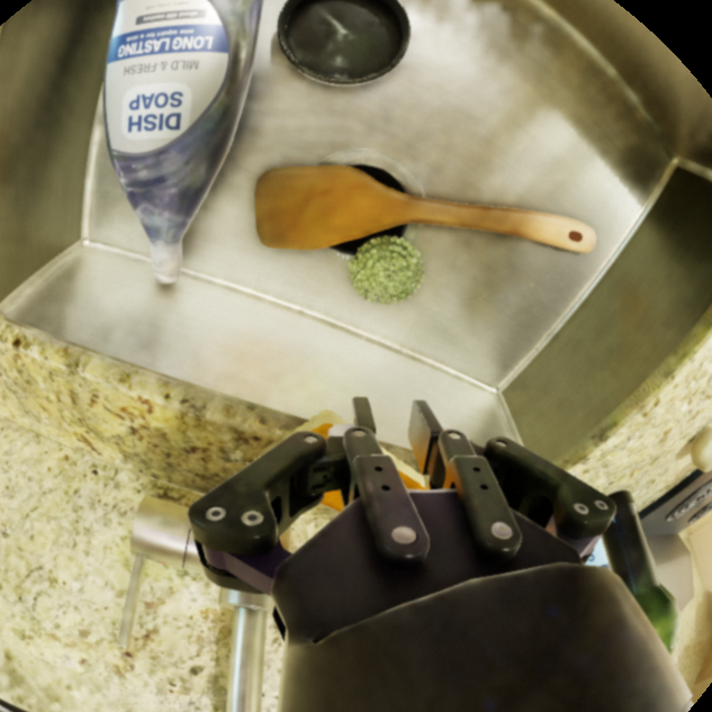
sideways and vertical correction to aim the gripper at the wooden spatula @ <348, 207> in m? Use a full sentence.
Before approaching the wooden spatula, the arm must first move 0.017 meters left and 0.126 meters up.

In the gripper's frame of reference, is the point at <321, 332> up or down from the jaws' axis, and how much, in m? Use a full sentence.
The gripper's vertical error to the point at <321, 332>, expressed in its own frame, is 0.011 meters up.

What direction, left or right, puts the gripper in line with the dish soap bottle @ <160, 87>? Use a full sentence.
The side of the gripper that the dish soap bottle @ <160, 87> is on is the left.

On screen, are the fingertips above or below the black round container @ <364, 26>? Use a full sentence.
The fingertips appear below the black round container @ <364, 26> in the camera image.

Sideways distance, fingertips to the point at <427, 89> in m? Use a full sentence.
Measured left/right from the fingertips, the point at <427, 89> sits 0.046 meters right.

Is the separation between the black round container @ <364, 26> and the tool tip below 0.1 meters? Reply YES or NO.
NO

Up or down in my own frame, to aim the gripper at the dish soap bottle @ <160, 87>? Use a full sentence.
In the tool frame, pointing straight at the dish soap bottle @ <160, 87> requires the gripper to move up.

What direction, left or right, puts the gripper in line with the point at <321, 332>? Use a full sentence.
Horizontally, the point at <321, 332> is offset from the gripper to the left.

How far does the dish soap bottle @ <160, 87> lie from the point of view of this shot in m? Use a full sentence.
In camera coordinates, the dish soap bottle @ <160, 87> has a depth of 0.136 meters.

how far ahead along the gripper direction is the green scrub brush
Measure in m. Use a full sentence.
Measured along the approach axis, the fingertips are short of the green scrub brush by 0.140 meters.

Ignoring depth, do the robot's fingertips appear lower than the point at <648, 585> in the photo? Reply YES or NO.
NO.

